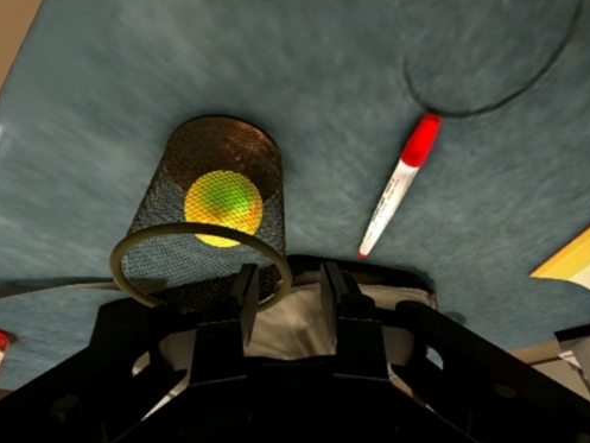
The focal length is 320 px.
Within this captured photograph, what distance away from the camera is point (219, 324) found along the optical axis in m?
0.090

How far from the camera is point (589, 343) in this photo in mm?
458

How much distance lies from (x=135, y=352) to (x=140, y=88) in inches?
6.01

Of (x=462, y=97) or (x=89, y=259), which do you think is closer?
(x=462, y=97)

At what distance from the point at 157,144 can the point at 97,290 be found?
228 millimetres

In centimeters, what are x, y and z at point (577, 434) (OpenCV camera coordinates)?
(5.5, 4.2, 6.1)

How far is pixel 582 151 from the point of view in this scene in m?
0.222

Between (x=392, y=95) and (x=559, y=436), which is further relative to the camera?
(x=392, y=95)

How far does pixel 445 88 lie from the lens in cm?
18.6

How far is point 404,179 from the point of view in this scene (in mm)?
220

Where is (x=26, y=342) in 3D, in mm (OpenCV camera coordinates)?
(-384, 174, 462)

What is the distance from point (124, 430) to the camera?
0.087 m

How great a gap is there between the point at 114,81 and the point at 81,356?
0.509 feet

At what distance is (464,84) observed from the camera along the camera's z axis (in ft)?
0.606

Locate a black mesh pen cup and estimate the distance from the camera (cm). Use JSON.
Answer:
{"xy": [254, 160], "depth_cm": 22.0}

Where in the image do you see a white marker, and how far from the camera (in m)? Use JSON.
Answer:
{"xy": [387, 201], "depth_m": 0.239}

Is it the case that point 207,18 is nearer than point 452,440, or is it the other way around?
point 452,440

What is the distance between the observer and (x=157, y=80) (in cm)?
18.0
